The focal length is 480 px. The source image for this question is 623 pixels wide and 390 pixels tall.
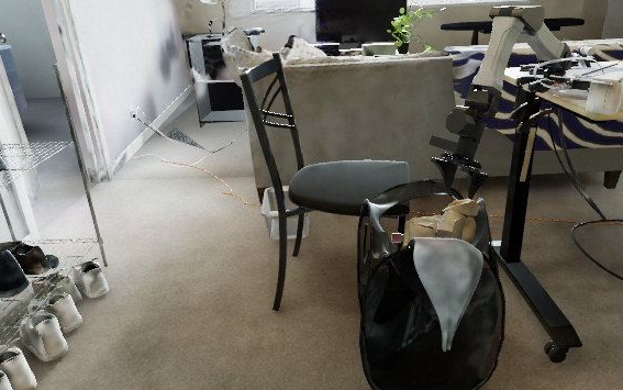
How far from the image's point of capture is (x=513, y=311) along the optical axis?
177.3cm

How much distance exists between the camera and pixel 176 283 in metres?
2.063

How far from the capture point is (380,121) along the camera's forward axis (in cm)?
245.7

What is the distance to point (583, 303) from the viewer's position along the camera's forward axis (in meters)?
1.791

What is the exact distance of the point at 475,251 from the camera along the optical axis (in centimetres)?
113.4

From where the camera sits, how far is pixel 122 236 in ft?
8.144

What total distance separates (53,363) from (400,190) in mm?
1323

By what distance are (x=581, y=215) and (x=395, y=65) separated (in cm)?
122.8

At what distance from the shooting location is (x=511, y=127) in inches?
93.60

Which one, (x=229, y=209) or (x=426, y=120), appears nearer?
(x=426, y=120)

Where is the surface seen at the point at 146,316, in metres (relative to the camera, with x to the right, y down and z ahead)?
(-0.640, 0.474, 1.867)

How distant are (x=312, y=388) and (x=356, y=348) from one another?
0.739 ft

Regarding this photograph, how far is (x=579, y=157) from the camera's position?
2583 mm

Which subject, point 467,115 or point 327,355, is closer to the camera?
point 467,115

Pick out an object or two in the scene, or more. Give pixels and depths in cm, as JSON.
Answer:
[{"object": "black chair", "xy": [338, 191], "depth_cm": 169.5}, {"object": "tennis shoe", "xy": [41, 337], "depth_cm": 164.0}, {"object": "shoe rack", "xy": [55, 67], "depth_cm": 185.8}, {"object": "cloth", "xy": [458, 269], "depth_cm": 112.3}]

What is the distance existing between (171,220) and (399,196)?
1.593m

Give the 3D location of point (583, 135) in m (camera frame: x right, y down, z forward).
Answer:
(1.382, -0.301, 2.406)

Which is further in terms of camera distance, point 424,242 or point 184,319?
point 184,319
